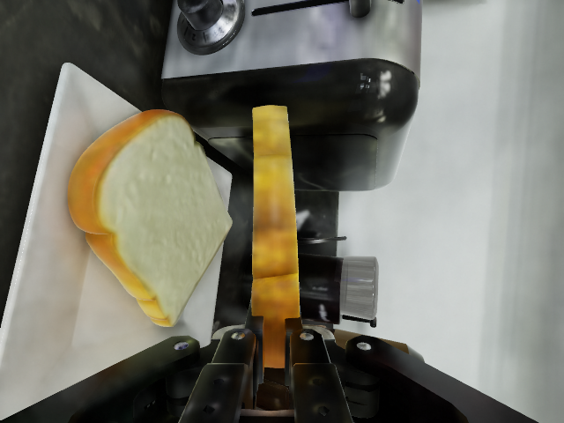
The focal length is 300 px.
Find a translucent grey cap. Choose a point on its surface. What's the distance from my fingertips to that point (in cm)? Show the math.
Where the fingertips would meet: pixel (275, 314), depth ≈ 14.9 cm
Translucent grey cap: pixel (358, 275), depth ≈ 35.6 cm
Forward = object depth - fingertip depth = 35.6 - 14.9 = 20.7 cm
Right of the fingertips ≈ 9.4 cm
Down from the fingertips ≈ 2.5 cm
Distance = √(forward² + right² + down²) = √(20.7² + 9.4² + 2.5²) = 22.9 cm
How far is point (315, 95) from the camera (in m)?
0.18
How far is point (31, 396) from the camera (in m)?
0.14
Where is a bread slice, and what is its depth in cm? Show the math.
Location: (273, 182)
Edges: (275, 105), (275, 368)
Span in the image = 368 - 105 = 263 px
Real span ≈ 13.5 cm
Distance = focal length × real span / span in the image = 300 × 13.5 / 263 = 15.4 cm
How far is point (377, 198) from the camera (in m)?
0.52
